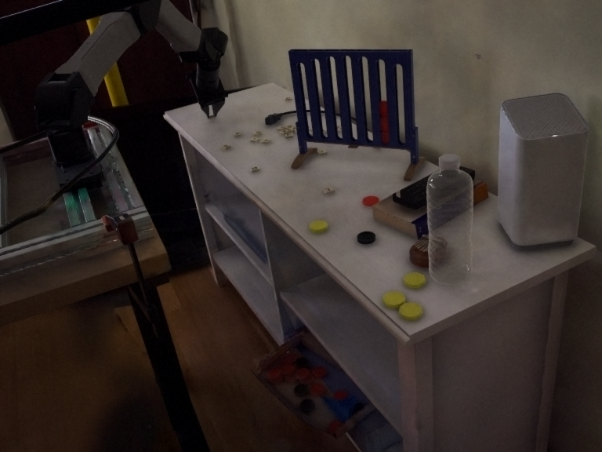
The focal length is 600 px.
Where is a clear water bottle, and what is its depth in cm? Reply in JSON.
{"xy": [458, 203], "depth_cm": 81.2}
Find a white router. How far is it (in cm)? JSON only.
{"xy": [536, 198], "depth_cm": 88.9}
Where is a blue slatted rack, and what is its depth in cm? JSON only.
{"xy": [324, 55], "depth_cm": 118.6}
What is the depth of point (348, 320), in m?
1.321
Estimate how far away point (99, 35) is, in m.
1.097
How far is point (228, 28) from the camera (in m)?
2.489
